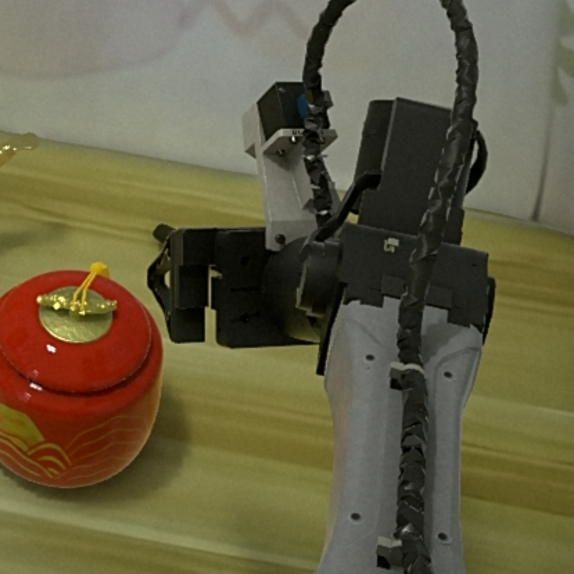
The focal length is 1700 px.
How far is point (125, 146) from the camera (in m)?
1.399
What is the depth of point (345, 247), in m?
0.775
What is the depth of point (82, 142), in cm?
140.3
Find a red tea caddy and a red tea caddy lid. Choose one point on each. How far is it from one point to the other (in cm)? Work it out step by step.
Red tea caddy: pixel (70, 438), depth ≈ 110.1 cm
Red tea caddy lid: pixel (82, 325), depth ≈ 110.6 cm
Difference in the image plane ≈ 7.3 cm
Depth difference = 110.6 − 110.1 = 0.5 cm
Total distance = √(difference in the image plane² + depth difference²) = √(7.3² + 0.5²) = 7.3 cm
